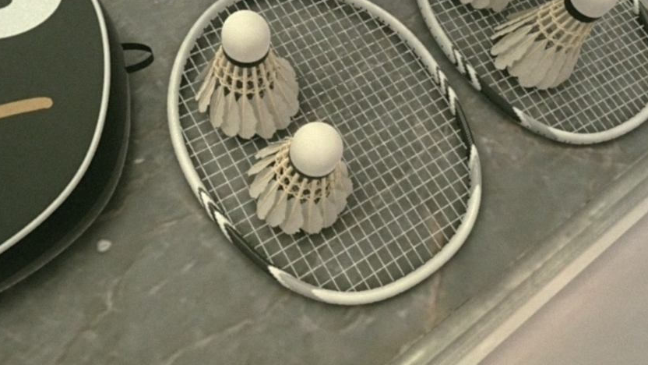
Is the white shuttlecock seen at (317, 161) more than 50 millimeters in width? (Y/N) Y.
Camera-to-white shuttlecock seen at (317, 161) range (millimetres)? Looks like 203 millimeters.
